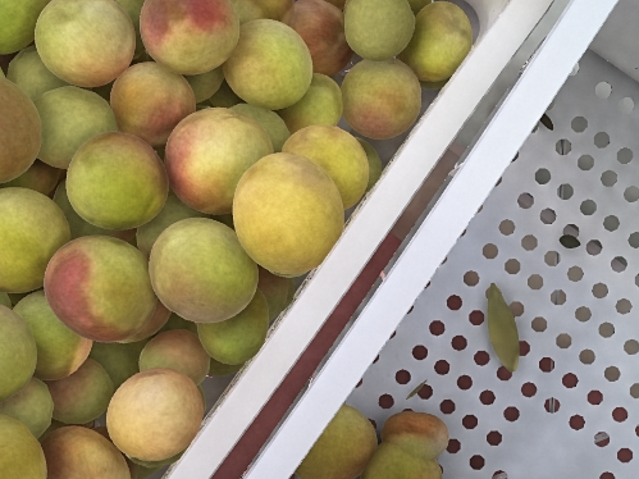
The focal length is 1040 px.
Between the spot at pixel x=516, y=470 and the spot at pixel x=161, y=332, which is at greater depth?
The spot at pixel x=516, y=470.
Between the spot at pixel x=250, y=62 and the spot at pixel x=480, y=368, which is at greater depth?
The spot at pixel x=480, y=368.
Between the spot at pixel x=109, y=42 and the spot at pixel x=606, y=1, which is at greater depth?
The spot at pixel x=109, y=42.
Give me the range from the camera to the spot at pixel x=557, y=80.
About 42.3 centimeters.
